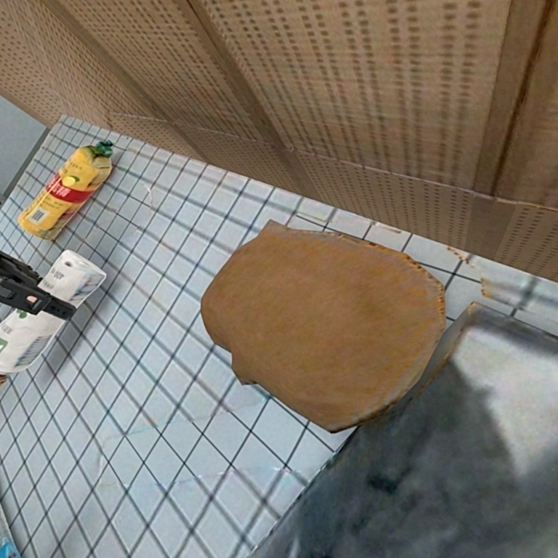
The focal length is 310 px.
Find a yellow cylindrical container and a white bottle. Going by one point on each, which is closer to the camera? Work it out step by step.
Yellow cylindrical container: at (82, 169), depth ≈ 56.3 cm
White bottle: at (27, 338), depth ≈ 40.7 cm
Compare the depths: 40.7 < 56.3
Closer to the camera: white bottle
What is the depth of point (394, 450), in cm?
23.3
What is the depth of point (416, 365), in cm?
23.0
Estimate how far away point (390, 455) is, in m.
0.233
